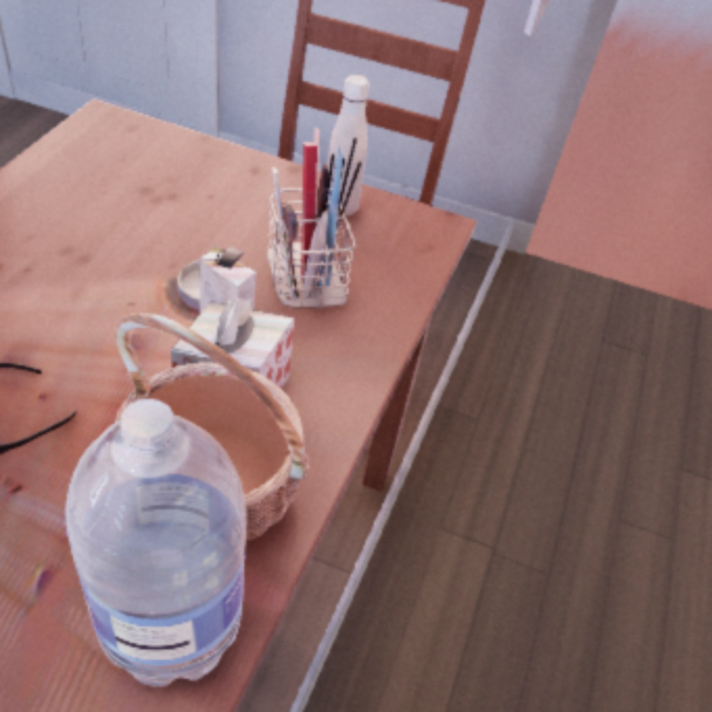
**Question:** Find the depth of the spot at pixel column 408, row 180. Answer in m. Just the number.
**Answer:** 2.57

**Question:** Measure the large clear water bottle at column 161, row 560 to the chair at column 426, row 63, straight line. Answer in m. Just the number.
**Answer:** 1.49

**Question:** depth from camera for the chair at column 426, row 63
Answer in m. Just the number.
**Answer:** 1.79

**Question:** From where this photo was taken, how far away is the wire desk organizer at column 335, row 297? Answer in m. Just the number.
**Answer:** 1.16

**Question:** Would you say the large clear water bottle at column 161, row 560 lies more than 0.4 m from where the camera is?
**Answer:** yes

